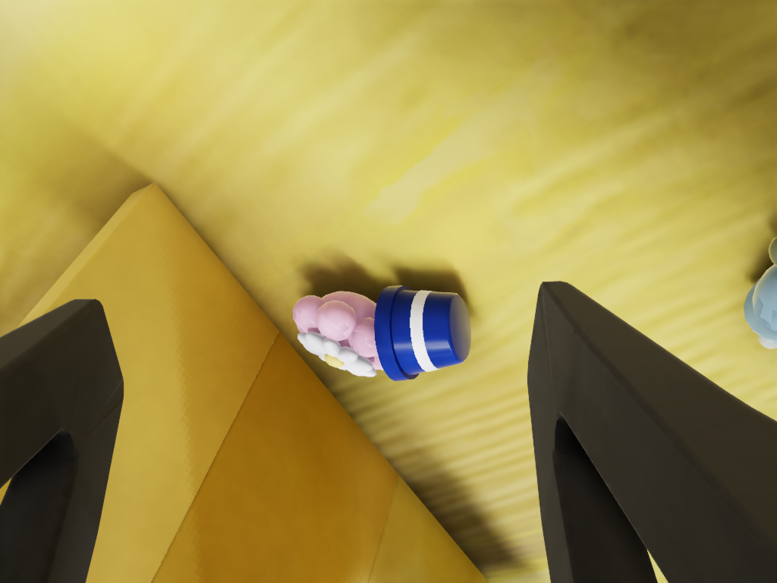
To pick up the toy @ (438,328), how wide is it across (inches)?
Approximately 0.7 inches.
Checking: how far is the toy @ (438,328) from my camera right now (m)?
The camera is 0.176 meters from the toy @ (438,328).
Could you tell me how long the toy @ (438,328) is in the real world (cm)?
About 4.2 centimeters, I think.
